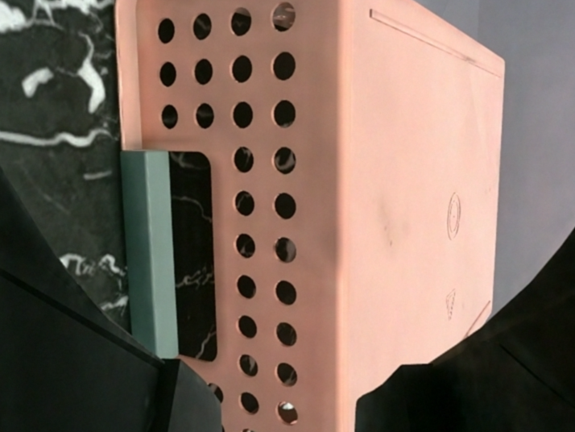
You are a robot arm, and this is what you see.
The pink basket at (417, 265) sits 22.7 cm from the camera.
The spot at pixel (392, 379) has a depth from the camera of 6.7 cm.
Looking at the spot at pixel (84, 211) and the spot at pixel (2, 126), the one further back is the spot at pixel (84, 211).
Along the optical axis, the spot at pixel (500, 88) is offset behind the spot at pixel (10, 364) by 32.9 cm.
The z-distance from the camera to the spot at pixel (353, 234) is 16.6 cm.
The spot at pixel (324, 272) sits 16.6 cm from the camera.
